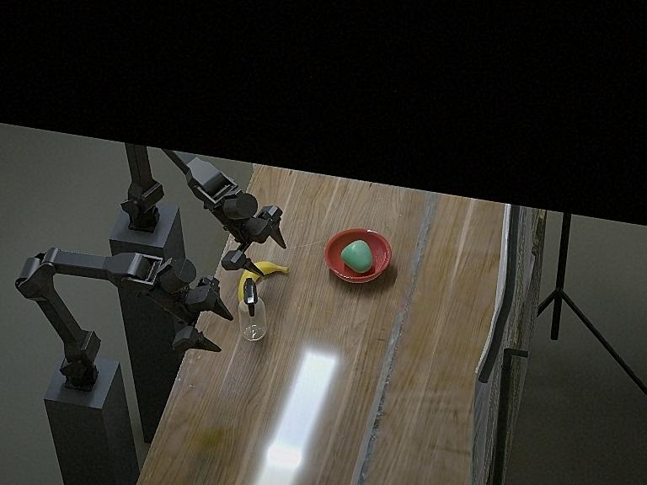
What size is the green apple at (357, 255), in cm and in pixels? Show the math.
Physical size ≈ 7.8 cm
Endpoints: (347, 245), (370, 268)
Apparent size = √((370 − 347)² + (268 − 245)²) = 33 px
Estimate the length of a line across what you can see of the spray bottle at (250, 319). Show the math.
Physical size ≈ 6.3 cm
Endpoints: (239, 320), (266, 318)
Apparent size = √((266 − 239)² + (320 − 318)²) = 27 px
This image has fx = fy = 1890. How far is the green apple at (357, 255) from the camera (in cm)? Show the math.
Distance = focal length × physical size / apparent size = 1890 × 7.8 / 33 = 446.7 cm
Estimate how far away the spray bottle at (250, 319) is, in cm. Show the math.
Distance = focal length × physical size / apparent size = 1890 × 6.3 / 27 = 441.0 cm
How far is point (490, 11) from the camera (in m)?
2.793
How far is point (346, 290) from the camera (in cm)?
452.0
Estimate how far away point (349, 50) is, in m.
2.747
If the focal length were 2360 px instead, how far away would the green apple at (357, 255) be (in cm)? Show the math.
Distance = focal length × physical size / apparent size = 2360 × 7.8 / 33 = 557.8 cm
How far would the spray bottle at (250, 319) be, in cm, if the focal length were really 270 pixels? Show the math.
Distance = focal length × physical size / apparent size = 270 × 6.3 / 27 = 63.0 cm
